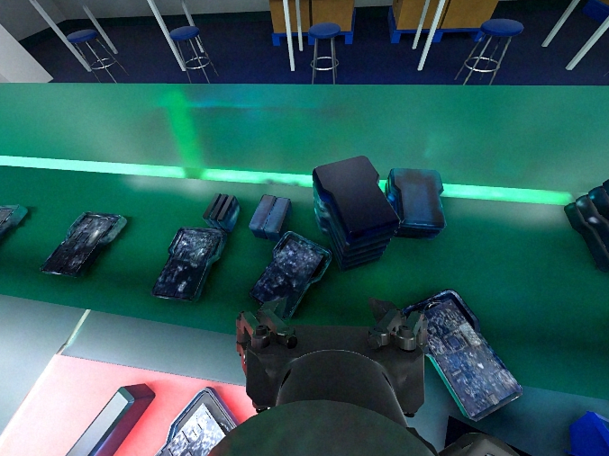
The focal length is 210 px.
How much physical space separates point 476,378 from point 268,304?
0.315 meters

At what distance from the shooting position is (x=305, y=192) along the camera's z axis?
506mm

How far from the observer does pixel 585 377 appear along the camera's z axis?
0.957ft

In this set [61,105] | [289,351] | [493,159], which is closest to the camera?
[289,351]

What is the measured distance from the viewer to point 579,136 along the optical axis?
529 mm

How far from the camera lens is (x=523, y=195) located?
17.75 inches

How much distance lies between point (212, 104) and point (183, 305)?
2.287 feet

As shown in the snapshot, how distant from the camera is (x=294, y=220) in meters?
0.467

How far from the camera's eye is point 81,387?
1.110 feet

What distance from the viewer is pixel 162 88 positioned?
33.38 inches

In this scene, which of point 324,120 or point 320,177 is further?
point 324,120

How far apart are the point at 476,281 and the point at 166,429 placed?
53.3cm

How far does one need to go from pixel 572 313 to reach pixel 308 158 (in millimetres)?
581

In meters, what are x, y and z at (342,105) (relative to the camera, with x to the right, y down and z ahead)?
(0.128, -0.409, 0.687)

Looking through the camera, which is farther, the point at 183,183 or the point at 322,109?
the point at 322,109

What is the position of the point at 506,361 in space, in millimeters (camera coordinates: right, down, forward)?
(299, 196, 309)

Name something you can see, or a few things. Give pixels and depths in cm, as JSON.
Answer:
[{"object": "dark circuit board", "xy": [289, 273], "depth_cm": 38.2}, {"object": "battery pack", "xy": [264, 213], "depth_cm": 42.3}, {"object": "shell", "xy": [367, 200], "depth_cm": 30.2}]

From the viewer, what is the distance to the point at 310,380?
7.4 cm
